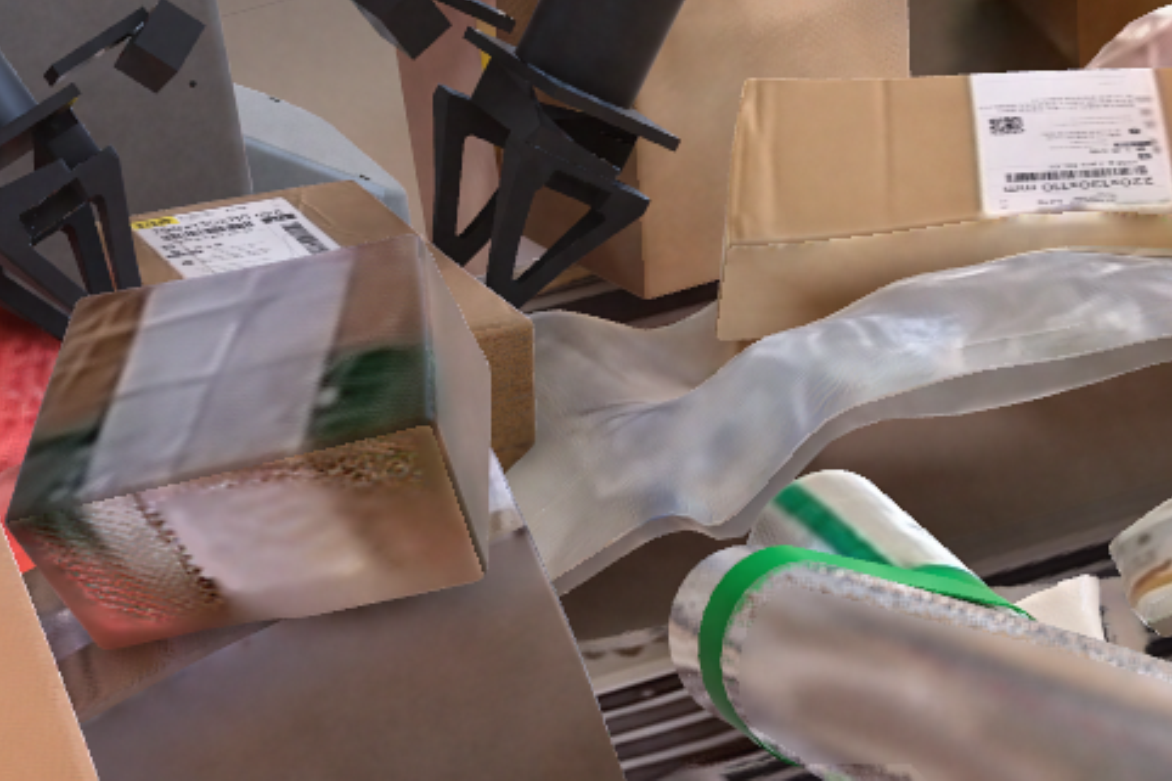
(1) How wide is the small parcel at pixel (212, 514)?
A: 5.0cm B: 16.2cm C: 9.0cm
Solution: B
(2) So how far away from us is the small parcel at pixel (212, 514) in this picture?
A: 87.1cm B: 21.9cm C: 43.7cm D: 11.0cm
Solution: A
